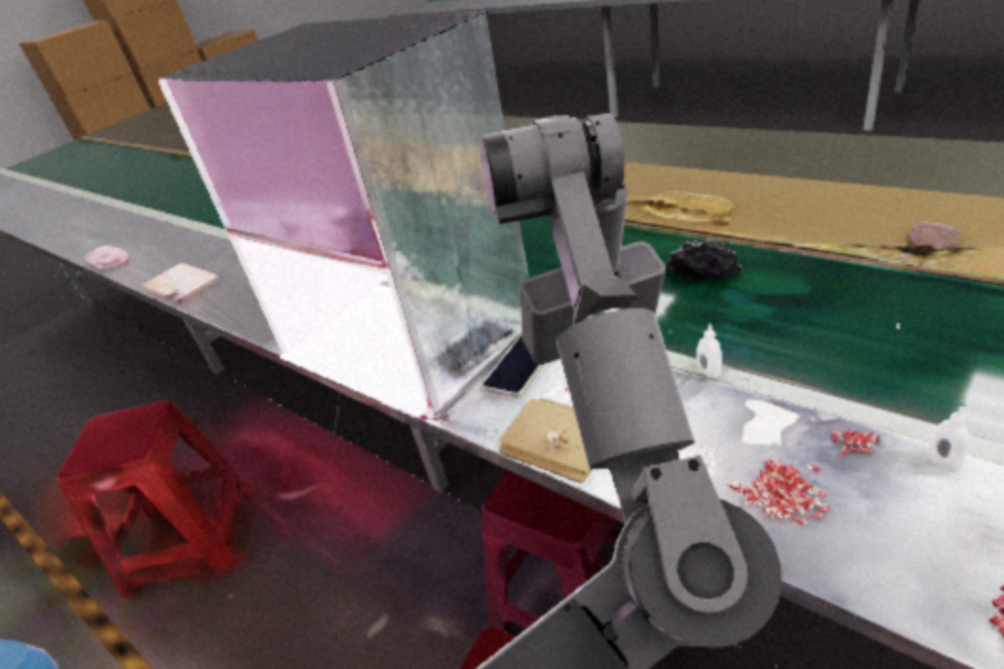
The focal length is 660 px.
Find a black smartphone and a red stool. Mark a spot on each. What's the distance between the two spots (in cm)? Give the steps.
Black smartphone: at (507, 384), depth ≈ 115.7 cm
Red stool: at (91, 462), depth ≈ 178.0 cm
Gap across the image ≈ 113.2 cm
Depth gap = 178.0 − 115.7 = 62.3 cm
Distance = √(gap across the image² + depth gap²) = √(113.2² + 62.3²) = 129.2 cm
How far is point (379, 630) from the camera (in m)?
1.73
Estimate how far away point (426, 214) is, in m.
1.00
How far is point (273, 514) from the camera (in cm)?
213.5
